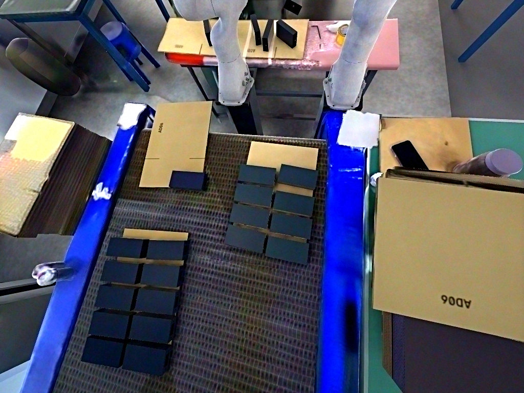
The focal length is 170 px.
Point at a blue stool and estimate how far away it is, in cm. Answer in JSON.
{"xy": [127, 46], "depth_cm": 177.4}
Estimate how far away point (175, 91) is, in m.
2.027
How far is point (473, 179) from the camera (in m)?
0.437
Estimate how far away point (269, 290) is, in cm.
66.0
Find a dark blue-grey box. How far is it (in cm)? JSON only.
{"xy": [260, 177], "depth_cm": 72.9}
